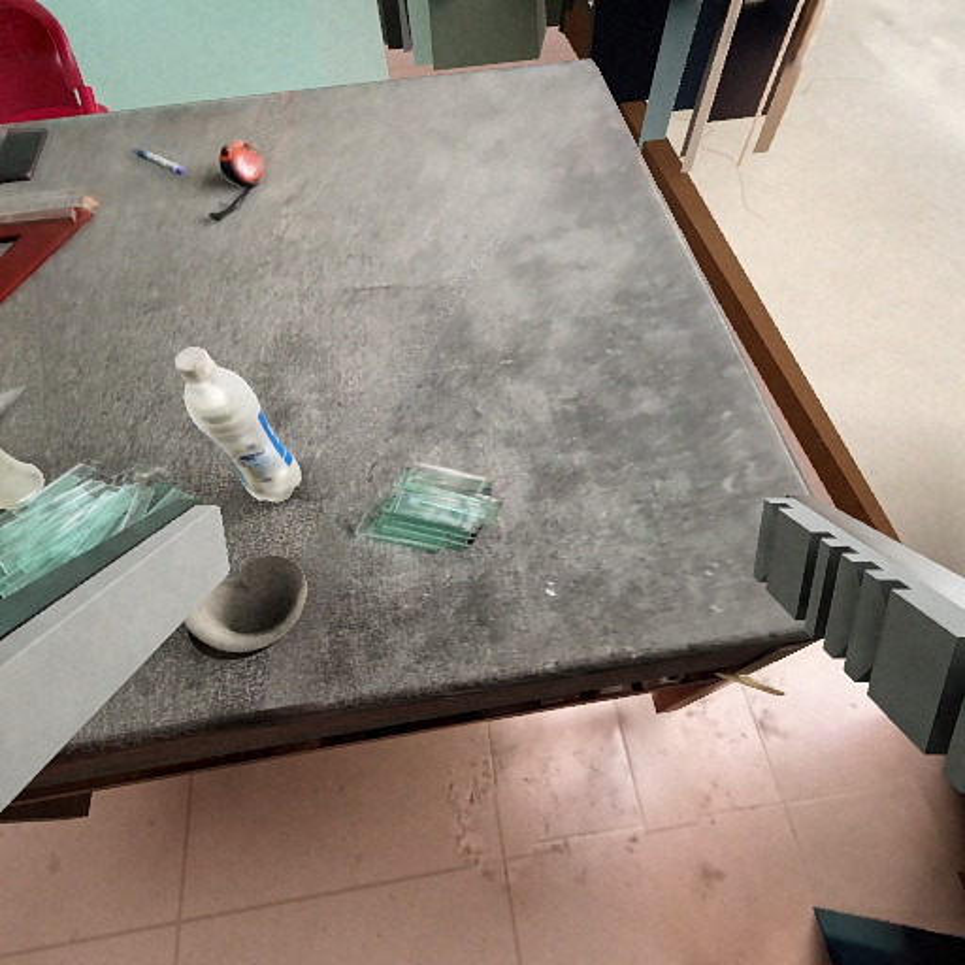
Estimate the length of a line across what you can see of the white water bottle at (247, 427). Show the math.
Physical size ~ 5.3 cm
Edge pixels: (218, 447), (265, 416)
Apparent size = sqrt((265 - 218)**2 + (447 - 416)**2) = 56 px
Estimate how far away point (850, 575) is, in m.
0.060
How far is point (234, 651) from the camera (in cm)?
55.6
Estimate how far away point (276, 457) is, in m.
0.600
